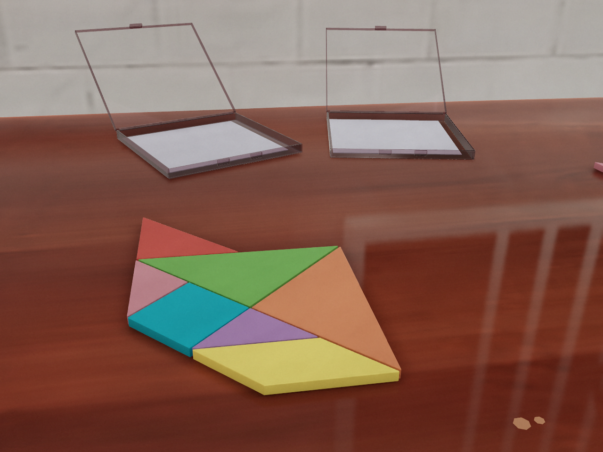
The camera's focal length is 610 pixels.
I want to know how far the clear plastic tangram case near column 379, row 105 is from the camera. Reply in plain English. Depth: 59.1 cm.
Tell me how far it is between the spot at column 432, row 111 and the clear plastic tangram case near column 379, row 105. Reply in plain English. Straight line: 5.0 cm.
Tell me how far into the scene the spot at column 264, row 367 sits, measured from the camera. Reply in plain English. About 23.9 cm from the camera.
